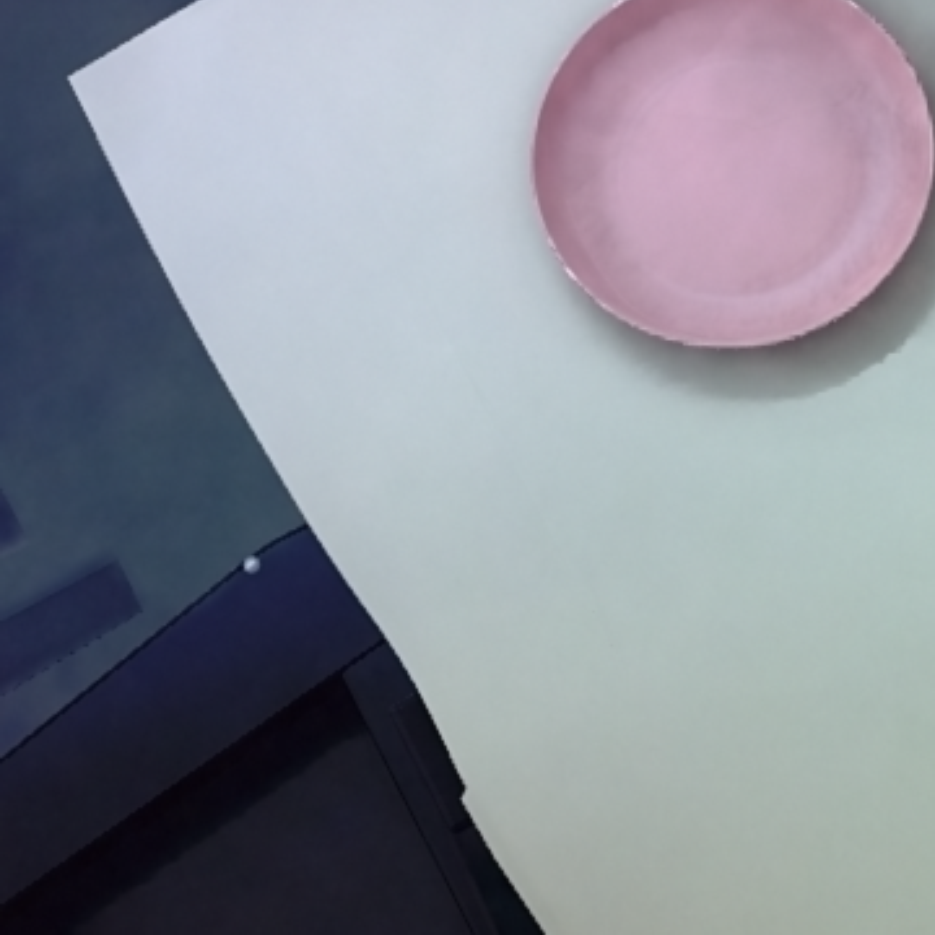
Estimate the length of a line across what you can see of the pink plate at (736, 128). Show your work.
Physical size ≈ 19.1 cm
Edge pixels: (529, 157), (934, 157)
Size in the image = 934 - 529 = 405 px
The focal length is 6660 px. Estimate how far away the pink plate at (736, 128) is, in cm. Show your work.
Depth = focal length * physical size / size in the image = 6660 * 19.1 / 405 = 314.1 cm
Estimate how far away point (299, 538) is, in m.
3.87
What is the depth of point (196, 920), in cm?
384.8
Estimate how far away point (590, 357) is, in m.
3.13
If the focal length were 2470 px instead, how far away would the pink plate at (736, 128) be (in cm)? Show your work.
Depth = focal length * physical size / size in the image = 2470 * 19.1 / 405 = 116.5 cm
